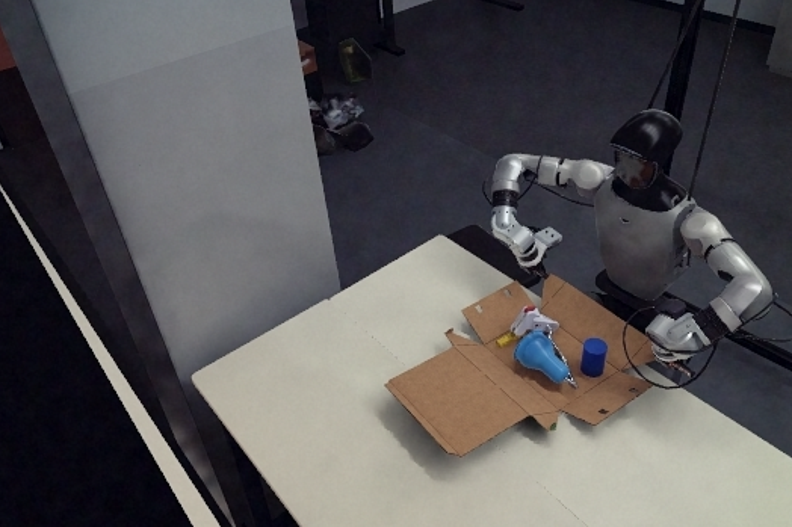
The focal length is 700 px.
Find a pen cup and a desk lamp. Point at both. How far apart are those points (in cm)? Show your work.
Pen cup: pixel (588, 363), depth: about 152.2 cm
Desk lamp: pixel (546, 361), depth: about 151.5 cm
Gap in the image plane: about 9.5 cm
Depth gap = 152.2 - 151.5 = 0.7 cm
Total distance = sqrt(gap in the image plane^2 + depth gap^2) = sqrt(9.5^2 + 0.7^2) = 9.5 cm
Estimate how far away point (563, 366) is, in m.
1.500
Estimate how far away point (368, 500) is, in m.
1.358
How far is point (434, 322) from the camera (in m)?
1.732
